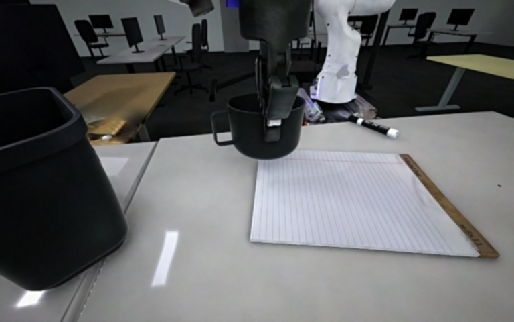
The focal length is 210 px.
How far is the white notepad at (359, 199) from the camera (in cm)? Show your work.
Real size ≈ 29.7 cm
Opposite edges: (255, 193), (455, 206)
Size in the image = √((455 - 255)² + (206 - 193)²) = 200 px
Distance from the camera = focal length · real size / size in the image = 210 · 29.7 / 200 = 31.2 cm
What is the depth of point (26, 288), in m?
0.208
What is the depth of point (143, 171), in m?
0.403
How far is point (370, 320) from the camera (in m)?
0.204
